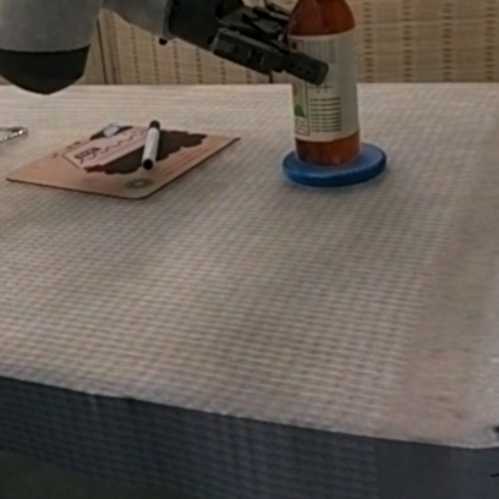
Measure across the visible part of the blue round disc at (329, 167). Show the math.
True size ≈ 10.3 cm
Edge pixels: (282, 173), (386, 160)
Size in pixels = √((386 − 282)² + (173 − 160)²) = 105 px
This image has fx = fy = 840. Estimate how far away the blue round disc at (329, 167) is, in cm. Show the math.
Distance = focal length × true size ÷ size in pixels = 840 × 10.3 ÷ 105 = 82.4 cm
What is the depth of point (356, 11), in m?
1.366
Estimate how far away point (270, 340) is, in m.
0.581
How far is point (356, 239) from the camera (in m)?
0.710
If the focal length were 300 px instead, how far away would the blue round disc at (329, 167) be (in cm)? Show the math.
Distance = focal length × true size ÷ size in pixels = 300 × 10.3 ÷ 105 = 29.4 cm
